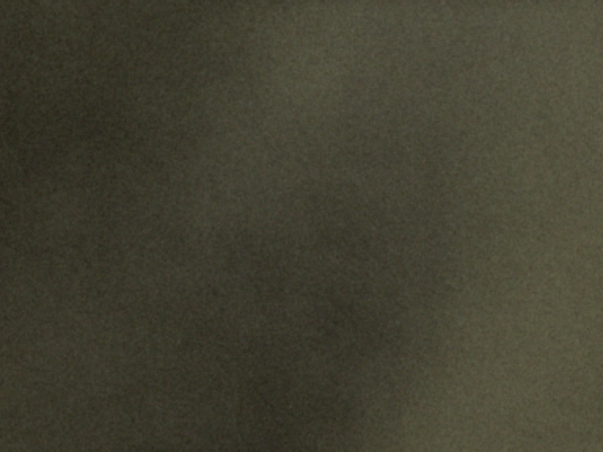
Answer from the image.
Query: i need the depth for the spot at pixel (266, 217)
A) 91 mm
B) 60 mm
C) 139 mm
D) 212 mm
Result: D
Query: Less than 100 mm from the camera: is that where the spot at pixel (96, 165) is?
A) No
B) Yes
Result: A
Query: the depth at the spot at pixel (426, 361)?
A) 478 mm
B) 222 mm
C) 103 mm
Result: B
